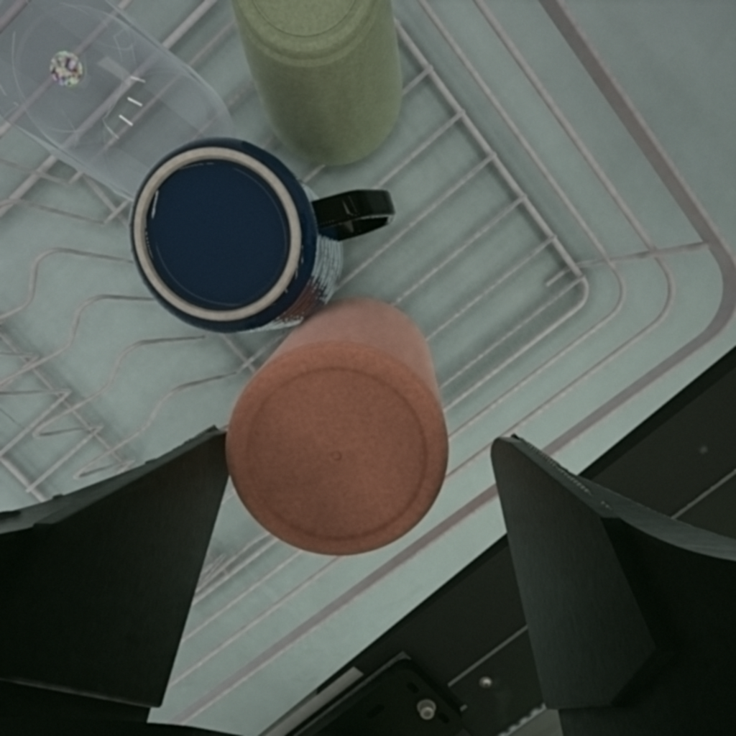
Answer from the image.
> camera to the orange cup at column 358, row 471 distance pls
Give it in m.
about 0.127 metres
> camera to pixel column 497, row 448 distance pls
Give it in m.
about 0.142 metres
> camera to the white wire dish rack at column 566, row 23 distance pls
Give it in m.
about 0.161 metres
> camera to pixel column 305, row 458 distance pls
Give it in m.
about 0.127 metres
> camera to pixel column 331, row 679 distance pls
Give it in m.
about 0.347 metres
> camera to the dark blue mug at column 272, row 246 distance pls
Give it in m.
about 0.185 metres
> what depth is pixel column 300, row 121 at
Give it in m.
about 0.211 metres
